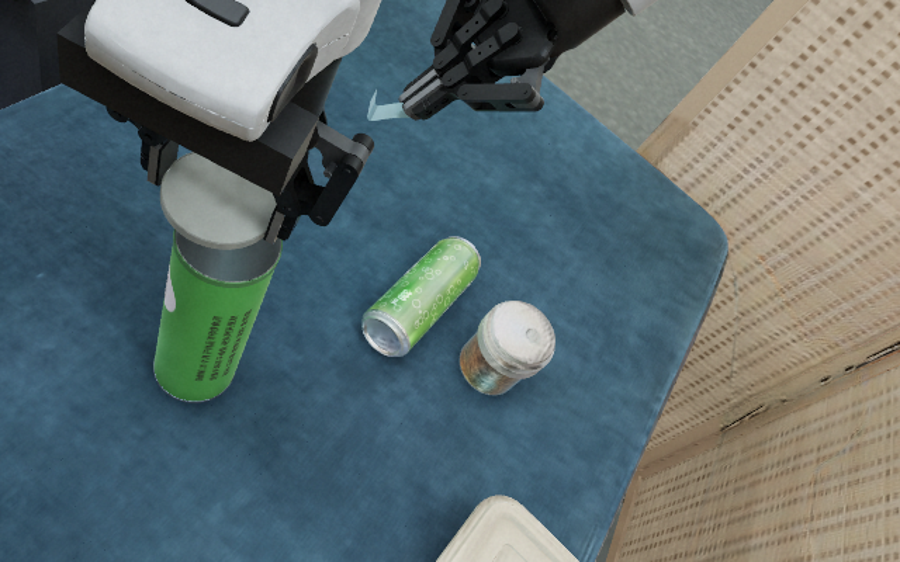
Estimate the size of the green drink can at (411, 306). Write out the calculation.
Real size ≈ 15.1 cm
Opposite edges: (372, 346), (473, 245)
Size in pixels = √((473 - 372)² + (346 - 245)²) = 143 px
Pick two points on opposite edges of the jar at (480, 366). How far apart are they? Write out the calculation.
Real size ≈ 6.2 cm
Opposite edges: (463, 347), (504, 393)
Size in pixels = √((504 - 463)² + (393 - 347)²) = 62 px
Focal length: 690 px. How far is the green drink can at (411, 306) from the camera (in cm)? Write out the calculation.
Distance = focal length · real size / size in pixels = 690 · 15.1 / 143 = 72.9 cm
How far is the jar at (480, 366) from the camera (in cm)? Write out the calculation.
Distance = focal length · real size / size in pixels = 690 · 6.2 / 62 = 69.0 cm
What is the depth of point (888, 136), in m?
0.89
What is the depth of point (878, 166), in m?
0.92
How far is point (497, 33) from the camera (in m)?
0.49
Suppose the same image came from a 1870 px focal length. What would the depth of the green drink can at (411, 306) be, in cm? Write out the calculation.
Distance = focal length · real size / size in pixels = 1870 · 15.1 / 143 = 197.5 cm
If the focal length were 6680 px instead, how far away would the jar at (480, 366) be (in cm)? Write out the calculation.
Distance = focal length · real size / size in pixels = 6680 · 6.2 / 62 = 668.0 cm
